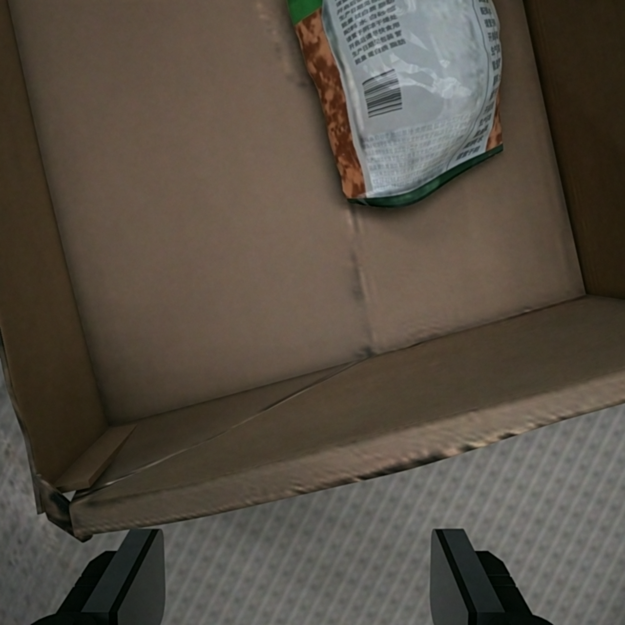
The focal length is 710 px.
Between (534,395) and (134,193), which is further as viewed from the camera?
(134,193)

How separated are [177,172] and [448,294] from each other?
140 millimetres

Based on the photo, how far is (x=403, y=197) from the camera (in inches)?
12.42

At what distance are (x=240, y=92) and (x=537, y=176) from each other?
14.6cm

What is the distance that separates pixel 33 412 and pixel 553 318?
217mm

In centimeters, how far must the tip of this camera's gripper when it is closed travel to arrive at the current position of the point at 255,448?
8.8

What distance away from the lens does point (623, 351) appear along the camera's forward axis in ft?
0.819

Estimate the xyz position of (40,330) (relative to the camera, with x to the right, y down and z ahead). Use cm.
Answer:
(-10.3, 0.7, 26.6)

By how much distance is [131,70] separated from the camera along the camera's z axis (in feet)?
1.074

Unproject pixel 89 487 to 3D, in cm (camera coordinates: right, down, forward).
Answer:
(-7.5, 5.9, 23.7)

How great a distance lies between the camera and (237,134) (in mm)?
330

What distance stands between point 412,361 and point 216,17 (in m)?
0.182

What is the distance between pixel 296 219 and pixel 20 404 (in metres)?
0.154

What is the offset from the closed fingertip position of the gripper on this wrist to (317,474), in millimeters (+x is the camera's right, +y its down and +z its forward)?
(5, -7, 66)

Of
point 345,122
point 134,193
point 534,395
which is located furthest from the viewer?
point 134,193

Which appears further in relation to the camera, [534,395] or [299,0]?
[299,0]

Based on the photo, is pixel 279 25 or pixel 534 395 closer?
pixel 534 395

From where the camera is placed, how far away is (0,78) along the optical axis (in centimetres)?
28.9

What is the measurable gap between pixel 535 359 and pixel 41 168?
23.1cm

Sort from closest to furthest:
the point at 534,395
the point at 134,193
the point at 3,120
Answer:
the point at 534,395 < the point at 3,120 < the point at 134,193

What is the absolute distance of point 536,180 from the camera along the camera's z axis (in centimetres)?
33.5

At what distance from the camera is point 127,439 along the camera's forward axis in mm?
299

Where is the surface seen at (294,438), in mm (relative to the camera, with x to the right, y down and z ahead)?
(-6, 44, 249)

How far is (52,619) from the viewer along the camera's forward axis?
119 mm

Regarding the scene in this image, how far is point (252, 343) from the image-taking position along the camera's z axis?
0.333 meters

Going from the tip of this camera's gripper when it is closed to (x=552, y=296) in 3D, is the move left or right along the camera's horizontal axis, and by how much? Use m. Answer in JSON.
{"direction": "right", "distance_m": 0.118}

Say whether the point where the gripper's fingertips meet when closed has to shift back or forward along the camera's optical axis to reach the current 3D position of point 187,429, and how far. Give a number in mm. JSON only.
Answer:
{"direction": "forward", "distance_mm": 131}
